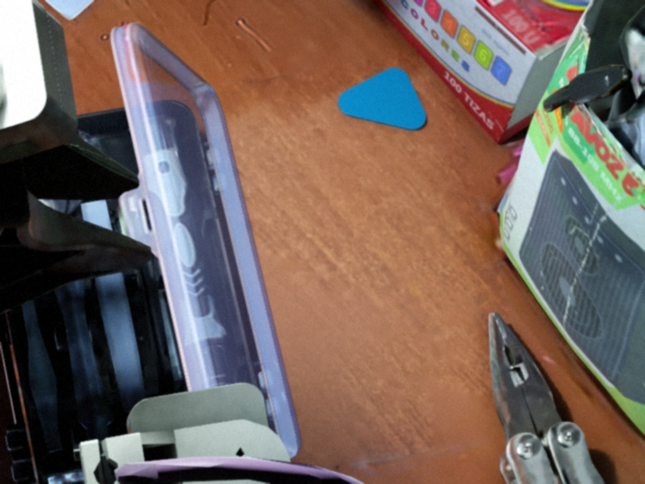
Give the depth of the blue opening pick at (367,97) relative to the camera. Report lengths in inches. Round it.
39
Please tell me the depth of the pry tools at (85,382) as seen from the camera. Report lengths in inches. Round it.
35
The silver folding multitool pliers at (560,451) is how far from the camera in inches? Round it.
36
How far does the camera sit from pixel (87,255) in inches? Round it.
32
Estimate how far from the lens pixel (574,138) is. Report lengths in inches. Round it.
33
Given pixel (77,272) and pixel (411,37), return the one farther from the camera.
pixel (411,37)
I'm trying to tell which is farther from the camera, pixel (152,449) or pixel (614,3).
pixel (614,3)
